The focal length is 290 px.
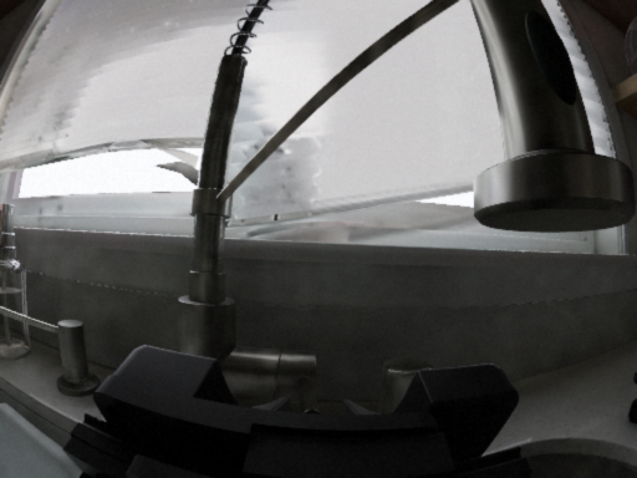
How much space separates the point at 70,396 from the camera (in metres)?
0.173

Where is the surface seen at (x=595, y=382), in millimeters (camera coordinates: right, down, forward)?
(353, 183, 206)

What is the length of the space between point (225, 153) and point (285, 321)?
0.557 ft

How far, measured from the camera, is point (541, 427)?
0.164 meters

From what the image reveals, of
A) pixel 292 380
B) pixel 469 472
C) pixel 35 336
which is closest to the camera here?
pixel 469 472

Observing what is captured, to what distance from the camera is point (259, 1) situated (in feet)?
0.668

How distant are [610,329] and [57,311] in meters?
0.862

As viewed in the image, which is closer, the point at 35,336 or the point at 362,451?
the point at 362,451

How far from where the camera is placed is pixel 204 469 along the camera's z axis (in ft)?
0.103

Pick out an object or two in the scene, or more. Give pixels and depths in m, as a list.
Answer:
- silver tap handle (290, 386): 0.189 m

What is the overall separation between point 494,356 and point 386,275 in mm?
178

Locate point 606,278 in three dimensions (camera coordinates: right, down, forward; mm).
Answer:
(472, 64, 294)

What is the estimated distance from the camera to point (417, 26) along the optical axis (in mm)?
100

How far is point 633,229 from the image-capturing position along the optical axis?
0.981 feet

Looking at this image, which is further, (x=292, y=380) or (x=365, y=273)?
(x=365, y=273)

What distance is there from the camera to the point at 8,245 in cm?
20.1

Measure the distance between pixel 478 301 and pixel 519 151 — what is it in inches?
10.85

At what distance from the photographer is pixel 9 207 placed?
0.202 m
